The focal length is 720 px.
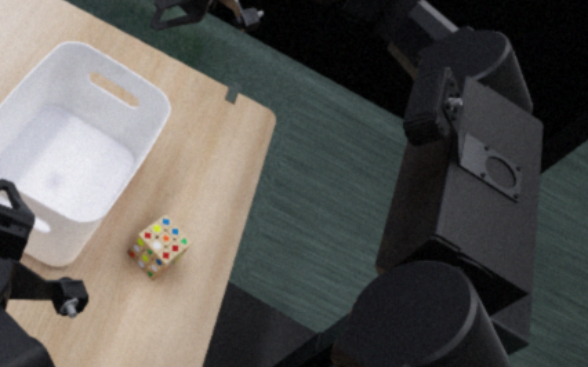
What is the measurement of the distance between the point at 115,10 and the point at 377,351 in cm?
183.1

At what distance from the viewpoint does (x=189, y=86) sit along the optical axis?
1.25 m

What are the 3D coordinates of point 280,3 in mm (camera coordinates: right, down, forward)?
(-41, -566, 2252)

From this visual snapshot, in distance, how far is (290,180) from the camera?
85.90 inches

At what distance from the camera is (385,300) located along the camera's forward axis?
66.8 cm

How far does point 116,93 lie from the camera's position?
1167 mm

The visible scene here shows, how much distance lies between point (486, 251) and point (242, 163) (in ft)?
1.95

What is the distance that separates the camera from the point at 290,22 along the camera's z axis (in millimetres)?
2302

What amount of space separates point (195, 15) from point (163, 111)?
0.497 feet

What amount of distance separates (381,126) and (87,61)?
163.0 cm

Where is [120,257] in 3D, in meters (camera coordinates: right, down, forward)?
(-0.246, 0.105, 1.013)

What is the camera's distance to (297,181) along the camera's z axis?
2.19 meters

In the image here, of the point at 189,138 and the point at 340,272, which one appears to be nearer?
the point at 189,138

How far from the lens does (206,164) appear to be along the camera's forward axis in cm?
117.8

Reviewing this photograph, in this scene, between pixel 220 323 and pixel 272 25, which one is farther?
pixel 272 25

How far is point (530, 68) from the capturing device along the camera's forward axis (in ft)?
7.43

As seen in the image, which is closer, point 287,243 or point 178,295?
point 178,295
